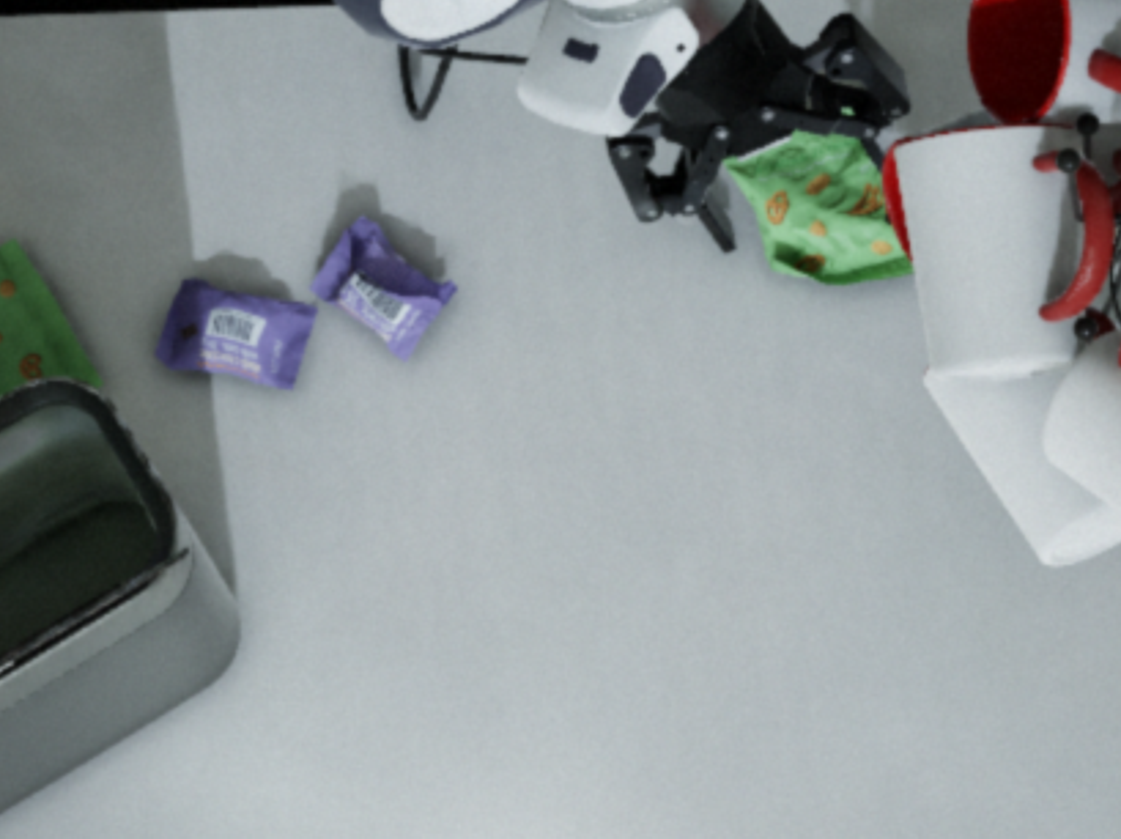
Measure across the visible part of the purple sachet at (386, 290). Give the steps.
Real span ≈ 6.5 cm
Edges: (332, 249), (430, 323)
Apparent span = √((430 − 332)² + (323 − 249)²) = 123 px
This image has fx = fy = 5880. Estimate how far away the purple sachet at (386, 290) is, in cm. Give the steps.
Distance = focal length × real span / apparent span = 5880 × 6.5 / 123 = 310.7 cm
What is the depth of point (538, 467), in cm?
301.9
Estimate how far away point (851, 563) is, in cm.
299.3
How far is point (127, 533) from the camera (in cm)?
301.5
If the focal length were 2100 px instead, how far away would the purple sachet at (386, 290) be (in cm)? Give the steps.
Distance = focal length × real span / apparent span = 2100 × 6.5 / 123 = 111.0 cm
